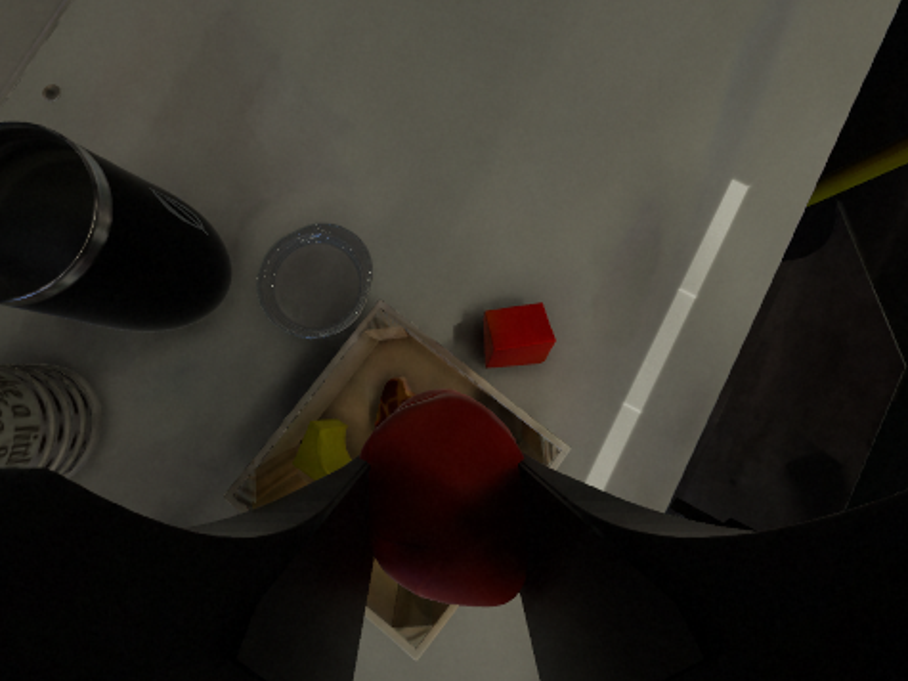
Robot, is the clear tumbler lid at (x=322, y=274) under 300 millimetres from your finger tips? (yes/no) Yes
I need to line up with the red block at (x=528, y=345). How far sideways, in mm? About 59 millimetres right, I think.
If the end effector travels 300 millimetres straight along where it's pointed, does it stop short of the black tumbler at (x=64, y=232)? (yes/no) No
